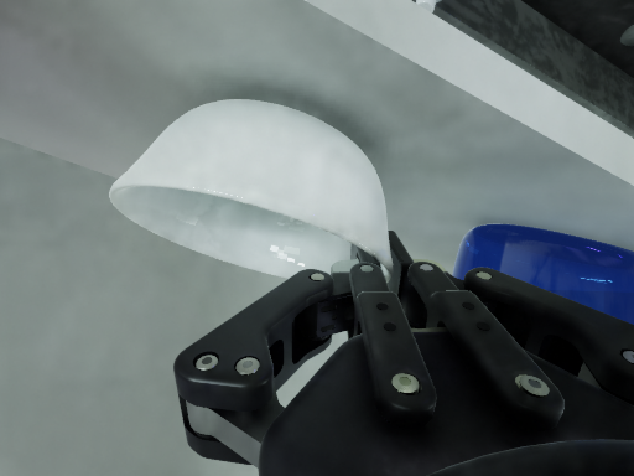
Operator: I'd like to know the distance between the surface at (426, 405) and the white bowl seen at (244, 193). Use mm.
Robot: The surface at (426, 405) and the white bowl seen at (244, 193) sit about 68 mm from each other.
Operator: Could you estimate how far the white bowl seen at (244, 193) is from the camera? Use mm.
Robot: The white bowl seen at (244, 193) lies at roughly 98 mm from the camera.
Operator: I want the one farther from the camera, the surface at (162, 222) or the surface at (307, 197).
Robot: Given the surface at (162, 222) and the surface at (307, 197), the farther one from the lens is the surface at (162, 222).
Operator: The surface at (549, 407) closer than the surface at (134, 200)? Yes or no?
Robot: Yes.
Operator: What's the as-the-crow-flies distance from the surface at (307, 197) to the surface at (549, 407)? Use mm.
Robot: As the crow flies, the surface at (307, 197) to the surface at (549, 407) is 75 mm.
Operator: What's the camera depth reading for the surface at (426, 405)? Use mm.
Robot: From the viewpoint of this photo, the surface at (426, 405) is 67 mm away.
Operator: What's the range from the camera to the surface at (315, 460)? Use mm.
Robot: Measured from the camera, the surface at (315, 460) is 63 mm away.
